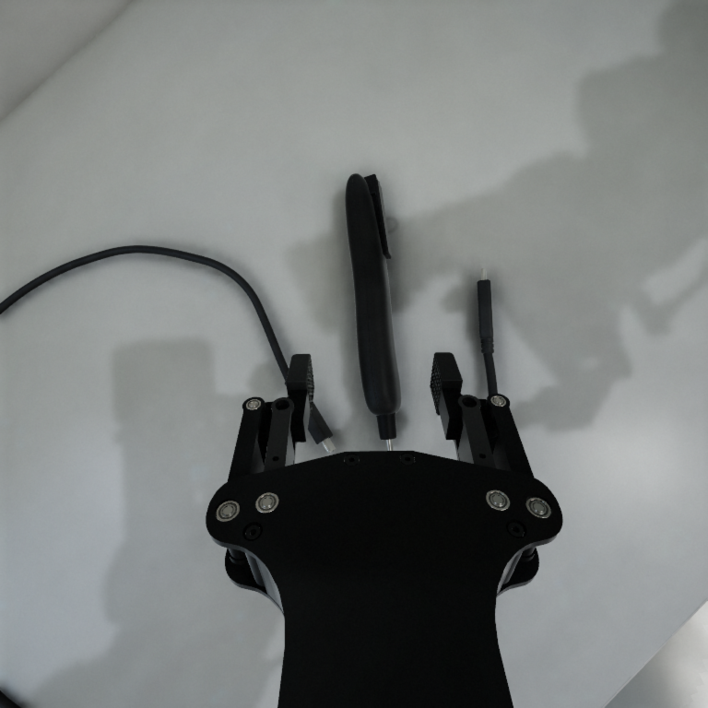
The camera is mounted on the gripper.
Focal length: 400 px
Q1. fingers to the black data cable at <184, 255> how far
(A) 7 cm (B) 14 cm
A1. (B) 14 cm

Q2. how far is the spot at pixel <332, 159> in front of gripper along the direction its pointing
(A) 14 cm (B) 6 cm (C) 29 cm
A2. (A) 14 cm

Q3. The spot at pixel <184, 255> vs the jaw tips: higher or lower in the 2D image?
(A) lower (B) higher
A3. (B) higher

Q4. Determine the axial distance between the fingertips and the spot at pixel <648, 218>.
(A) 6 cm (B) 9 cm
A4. (B) 9 cm

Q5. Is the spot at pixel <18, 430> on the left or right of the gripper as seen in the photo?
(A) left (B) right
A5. (A) left

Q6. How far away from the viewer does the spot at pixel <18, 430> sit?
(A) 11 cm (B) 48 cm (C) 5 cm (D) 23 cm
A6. (D) 23 cm

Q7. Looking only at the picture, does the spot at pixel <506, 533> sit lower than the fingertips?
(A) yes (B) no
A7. (A) yes

